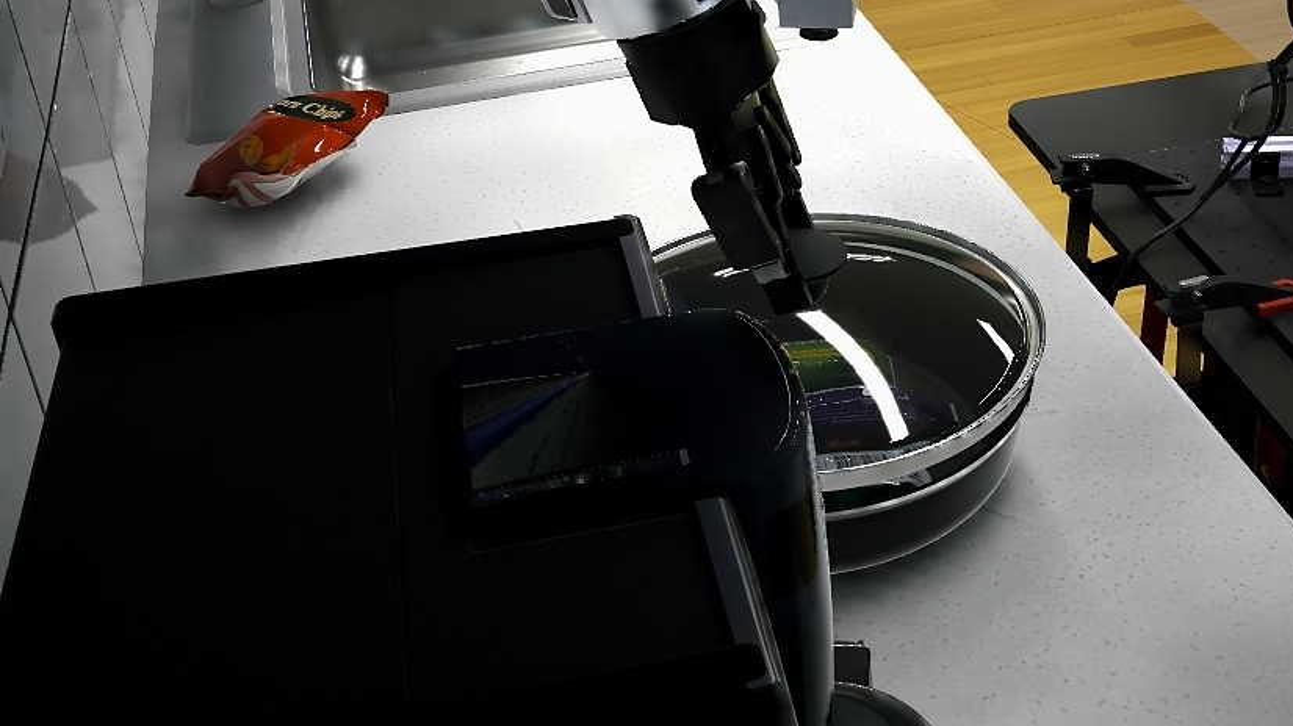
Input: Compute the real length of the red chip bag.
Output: 0.15 meters
